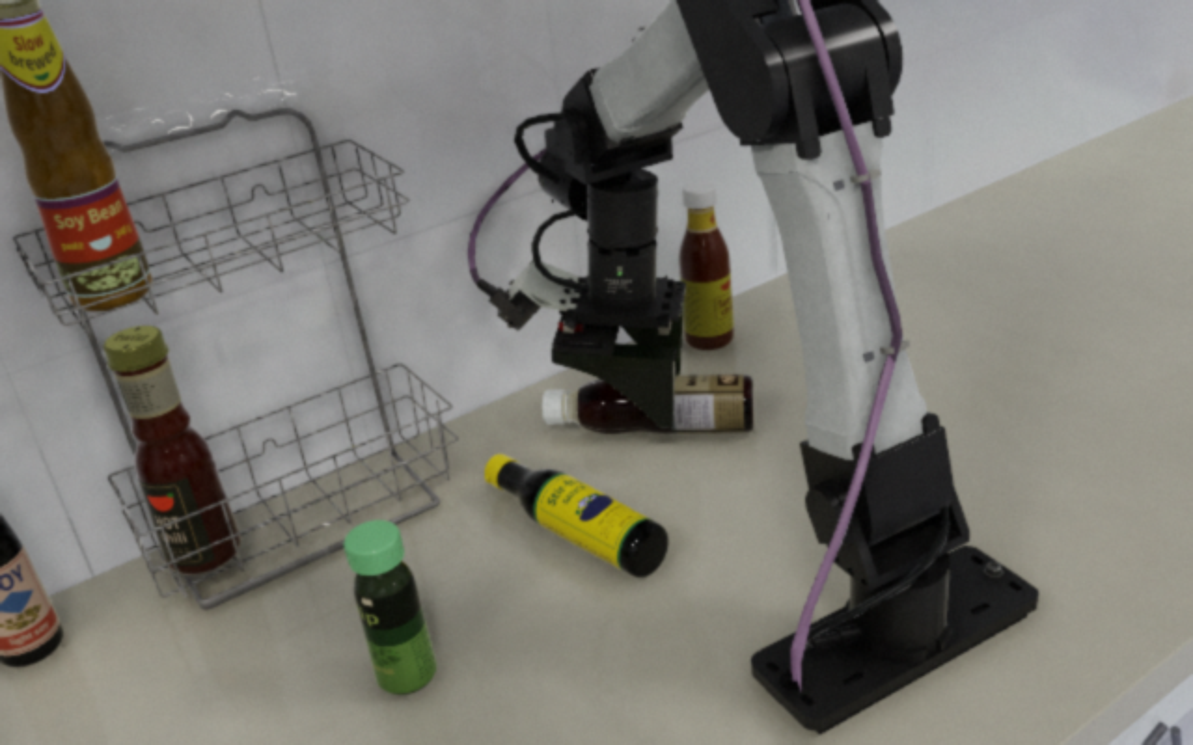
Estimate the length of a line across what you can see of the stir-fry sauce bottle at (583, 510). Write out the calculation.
Real size ~ 4.4 cm
Edge pixels: (568, 539), (595, 489)
Size in the image = sqrt((595 - 568)**2 + (539 - 489)**2) = 57 px
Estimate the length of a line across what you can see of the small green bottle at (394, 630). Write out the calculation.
Real size ~ 4.1 cm
Edge pixels: (365, 638), (426, 622)
Size in the image = sqrt((426 - 365)**2 + (638 - 622)**2) = 63 px
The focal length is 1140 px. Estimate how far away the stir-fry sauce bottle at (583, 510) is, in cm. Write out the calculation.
Distance = focal length * real size / size in the image = 1140 * 4.4 / 57 = 88.0 cm
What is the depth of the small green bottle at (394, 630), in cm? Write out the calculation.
Distance = focal length * real size / size in the image = 1140 * 4.1 / 63 = 74.2 cm
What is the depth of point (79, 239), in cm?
75.4
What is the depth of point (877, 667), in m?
0.732
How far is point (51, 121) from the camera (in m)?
0.716
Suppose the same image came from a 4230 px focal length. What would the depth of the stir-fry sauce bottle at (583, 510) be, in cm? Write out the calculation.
Distance = focal length * real size / size in the image = 4230 * 4.4 / 57 = 326.5 cm
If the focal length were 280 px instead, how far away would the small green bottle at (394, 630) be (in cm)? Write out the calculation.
Distance = focal length * real size / size in the image = 280 * 4.1 / 63 = 18.2 cm
